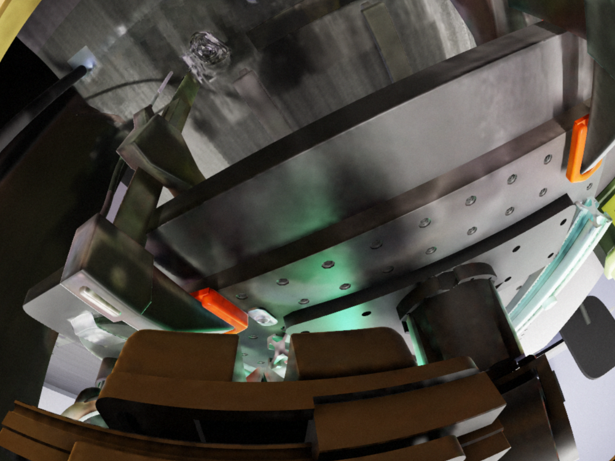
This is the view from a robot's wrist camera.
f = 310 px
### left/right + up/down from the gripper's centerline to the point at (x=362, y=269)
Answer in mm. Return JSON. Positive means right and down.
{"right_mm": 53, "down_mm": -48}

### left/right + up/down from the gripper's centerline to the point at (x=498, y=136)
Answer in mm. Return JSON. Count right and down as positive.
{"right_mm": 111, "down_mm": -122}

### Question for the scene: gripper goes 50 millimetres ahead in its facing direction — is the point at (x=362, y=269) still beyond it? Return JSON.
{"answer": false}

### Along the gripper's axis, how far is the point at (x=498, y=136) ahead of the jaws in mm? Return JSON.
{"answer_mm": 8}

